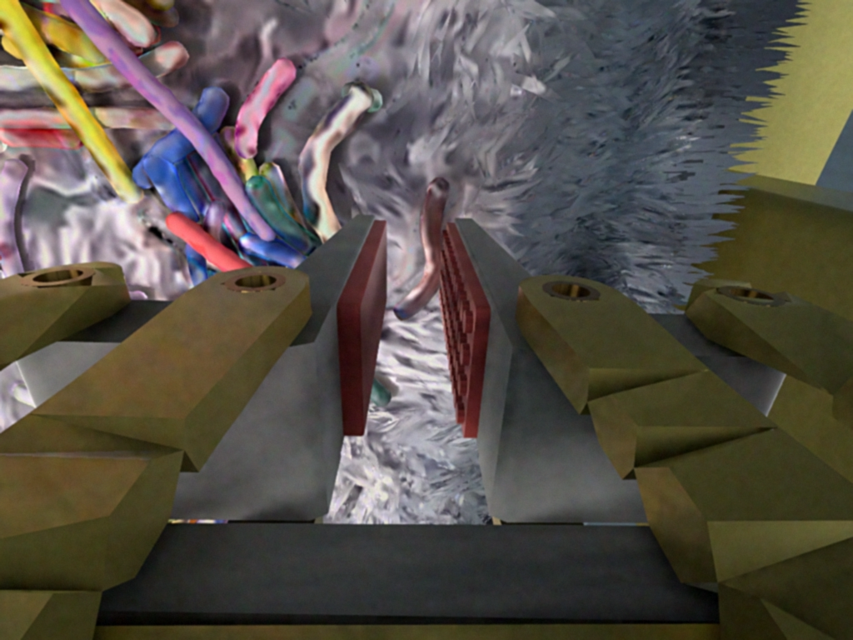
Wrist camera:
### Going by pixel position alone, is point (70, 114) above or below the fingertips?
above

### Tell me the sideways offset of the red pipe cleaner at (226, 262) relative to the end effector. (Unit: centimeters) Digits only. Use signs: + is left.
6

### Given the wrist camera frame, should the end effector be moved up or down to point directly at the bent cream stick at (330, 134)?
up

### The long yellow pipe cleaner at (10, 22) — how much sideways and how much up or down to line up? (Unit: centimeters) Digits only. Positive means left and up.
10, 6

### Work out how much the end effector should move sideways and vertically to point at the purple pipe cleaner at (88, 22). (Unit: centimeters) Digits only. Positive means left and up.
8, 5

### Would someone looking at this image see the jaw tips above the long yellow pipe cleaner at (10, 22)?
no

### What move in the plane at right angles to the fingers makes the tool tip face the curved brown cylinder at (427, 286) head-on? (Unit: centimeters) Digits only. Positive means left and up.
0, -2

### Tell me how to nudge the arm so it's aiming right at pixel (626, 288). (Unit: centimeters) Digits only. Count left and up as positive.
-13, -6

